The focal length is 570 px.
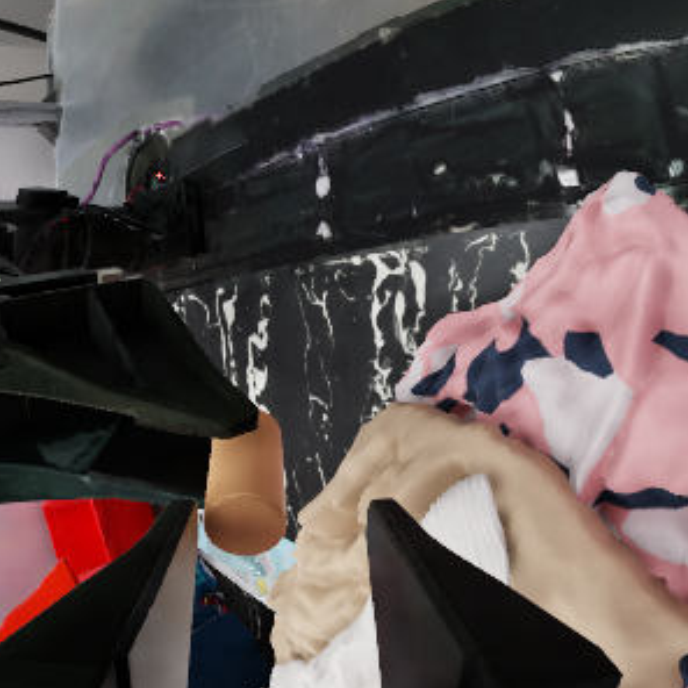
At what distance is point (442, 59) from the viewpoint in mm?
292

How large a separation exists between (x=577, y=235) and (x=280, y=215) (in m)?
0.224

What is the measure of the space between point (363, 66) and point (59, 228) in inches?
10.27

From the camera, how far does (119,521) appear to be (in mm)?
529

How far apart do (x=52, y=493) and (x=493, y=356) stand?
0.204 metres

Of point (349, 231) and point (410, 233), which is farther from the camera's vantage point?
point (349, 231)

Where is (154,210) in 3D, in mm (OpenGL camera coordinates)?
(-163, 121, -470)

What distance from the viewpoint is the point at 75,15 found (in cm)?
62.8

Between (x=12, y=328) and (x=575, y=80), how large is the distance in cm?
27.0

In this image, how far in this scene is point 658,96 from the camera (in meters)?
0.220

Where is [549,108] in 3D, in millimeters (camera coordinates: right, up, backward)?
(106, 120, -259)

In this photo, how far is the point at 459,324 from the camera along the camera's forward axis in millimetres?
288

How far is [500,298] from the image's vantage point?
0.932 ft

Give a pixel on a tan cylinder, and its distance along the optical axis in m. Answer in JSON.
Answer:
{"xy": [240, 475], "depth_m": 0.134}

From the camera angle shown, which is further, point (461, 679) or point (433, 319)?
point (433, 319)

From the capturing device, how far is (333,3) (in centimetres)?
33.9

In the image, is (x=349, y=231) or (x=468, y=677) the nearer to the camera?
(x=468, y=677)

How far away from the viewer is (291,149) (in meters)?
0.379
